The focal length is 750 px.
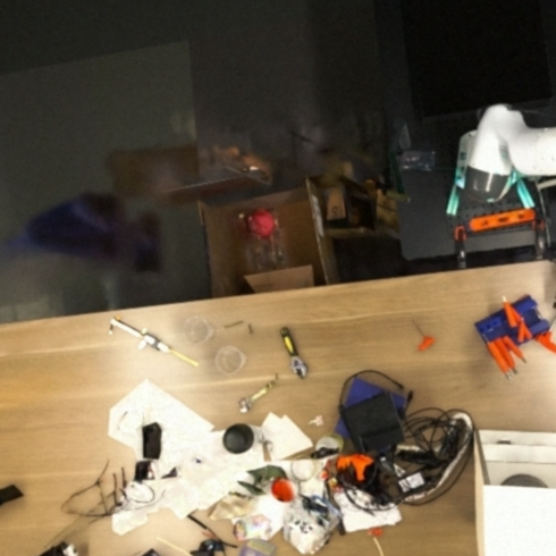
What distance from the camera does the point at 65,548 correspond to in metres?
2.542

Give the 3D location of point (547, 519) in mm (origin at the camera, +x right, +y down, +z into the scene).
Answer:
(508, 454, 1431)

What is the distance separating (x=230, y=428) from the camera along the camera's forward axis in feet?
7.968

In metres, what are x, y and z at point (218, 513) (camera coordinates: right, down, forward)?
(-0.192, 0.760, 2.464)

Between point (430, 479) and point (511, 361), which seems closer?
point (511, 361)

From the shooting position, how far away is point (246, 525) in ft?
8.144

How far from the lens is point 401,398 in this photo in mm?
2324

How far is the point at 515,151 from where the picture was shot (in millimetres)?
1778

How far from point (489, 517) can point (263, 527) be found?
116.3 cm

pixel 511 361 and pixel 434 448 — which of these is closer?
pixel 511 361

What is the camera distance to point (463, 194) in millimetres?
2255

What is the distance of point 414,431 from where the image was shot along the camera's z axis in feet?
7.705

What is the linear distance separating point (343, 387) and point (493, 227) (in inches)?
27.33

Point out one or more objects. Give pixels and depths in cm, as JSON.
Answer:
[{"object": "orange spirit level", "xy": [489, 224], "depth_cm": 225.0}, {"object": "large white sheet", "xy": [191, 431], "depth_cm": 255.5}]

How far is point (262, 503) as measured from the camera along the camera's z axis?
248.0 cm

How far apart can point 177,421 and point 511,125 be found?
4.768 ft

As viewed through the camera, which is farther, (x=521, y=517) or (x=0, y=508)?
(x=0, y=508)

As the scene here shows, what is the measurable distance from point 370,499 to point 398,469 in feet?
0.453
